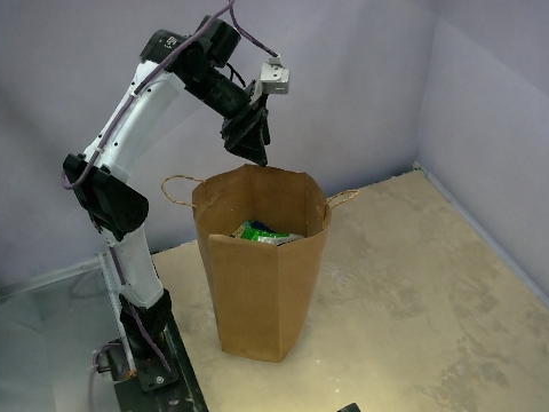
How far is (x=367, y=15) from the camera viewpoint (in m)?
1.311

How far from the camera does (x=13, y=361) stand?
1.235 m

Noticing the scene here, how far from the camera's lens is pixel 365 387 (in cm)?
116.8

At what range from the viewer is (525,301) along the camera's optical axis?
1294 millimetres

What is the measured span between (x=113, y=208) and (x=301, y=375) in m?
0.501

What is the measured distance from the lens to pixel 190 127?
131.8 cm

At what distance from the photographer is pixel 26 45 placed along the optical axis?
1081 mm

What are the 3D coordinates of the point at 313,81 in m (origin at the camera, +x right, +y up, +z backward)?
(0.086, 0.269, -1.367)

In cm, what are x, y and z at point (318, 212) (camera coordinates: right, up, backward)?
(8.2, -1.2, -117.5)

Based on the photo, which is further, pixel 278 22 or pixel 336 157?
pixel 336 157

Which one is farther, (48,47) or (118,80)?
(118,80)

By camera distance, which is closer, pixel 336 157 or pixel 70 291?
pixel 70 291

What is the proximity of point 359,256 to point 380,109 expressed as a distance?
360 mm

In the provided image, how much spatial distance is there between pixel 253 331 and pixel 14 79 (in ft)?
2.052

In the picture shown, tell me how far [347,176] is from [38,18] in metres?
0.828

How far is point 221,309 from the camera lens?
1164 millimetres

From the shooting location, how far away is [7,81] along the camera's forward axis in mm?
1108

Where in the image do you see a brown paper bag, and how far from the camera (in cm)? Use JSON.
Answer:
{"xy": [278, 298], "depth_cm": 110.7}
